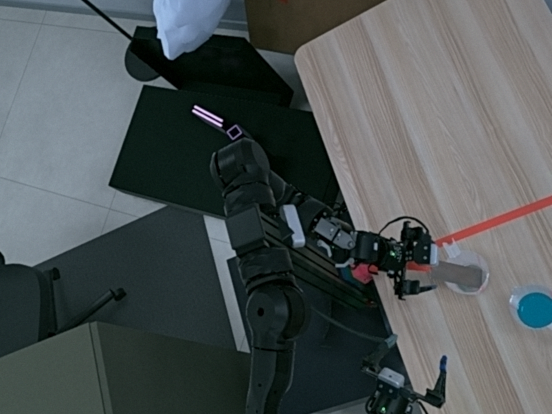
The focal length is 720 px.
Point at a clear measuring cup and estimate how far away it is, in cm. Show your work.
Location: (531, 299)
Edges: (530, 283), (530, 329)
Size in the image = 329 - 283 = 46 px
Real size ~ 9.3 cm
Distance from the camera = focal length * real size / size in the image = 720 * 9.3 / 46 = 145.6 cm
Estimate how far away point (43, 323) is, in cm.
254.6
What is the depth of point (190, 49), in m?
2.366
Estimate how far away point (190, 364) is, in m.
2.053
